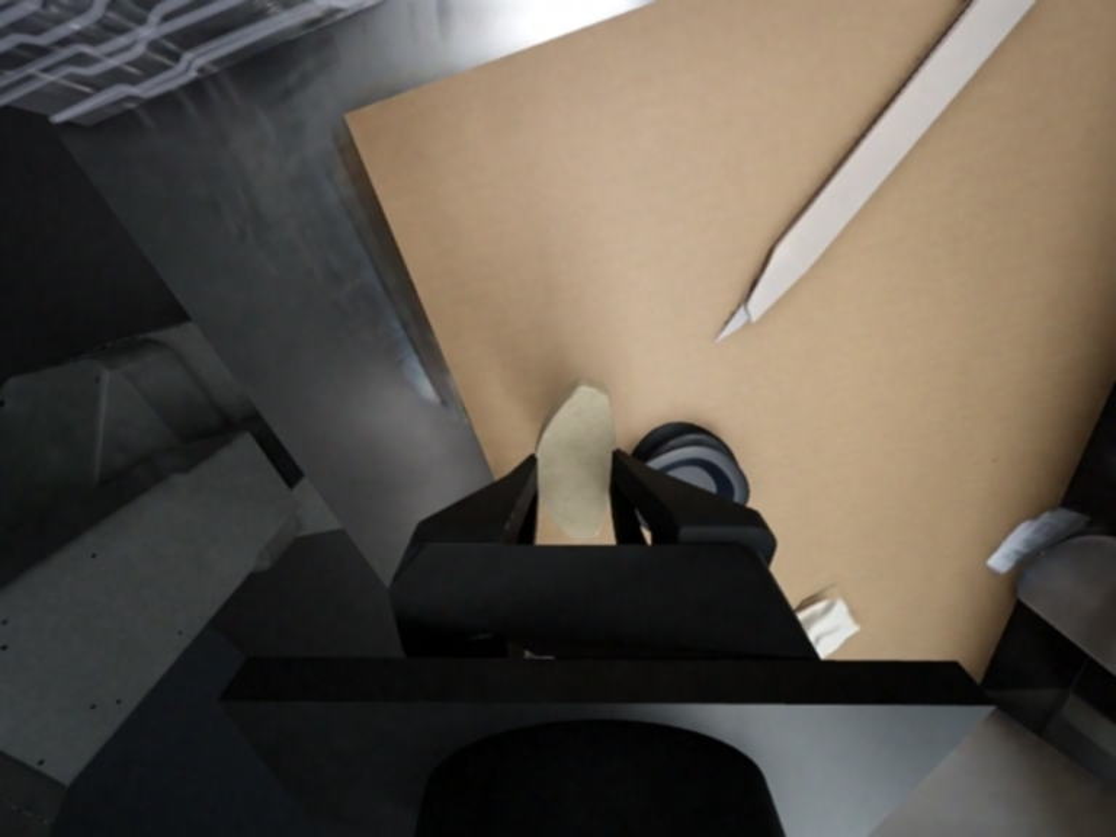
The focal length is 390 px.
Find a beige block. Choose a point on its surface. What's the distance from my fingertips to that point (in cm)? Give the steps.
Where the fingertips would meet: at (573, 464), depth ≈ 15.7 cm
Beige block: at (563, 475), depth ≈ 15.0 cm
Forward = object depth - fingertip depth = 15.0 - 15.7 = -0.7 cm
Right of the fingertips ≈ -0.4 cm
Down from the fingertips ≈ 0.4 cm
Total distance = √(forward² + right² + down²) = √((-0.7)² + (-0.4)² + 0.4²) = 0.9 cm
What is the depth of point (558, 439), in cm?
14.2
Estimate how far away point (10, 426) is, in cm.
61.9
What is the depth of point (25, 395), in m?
0.620
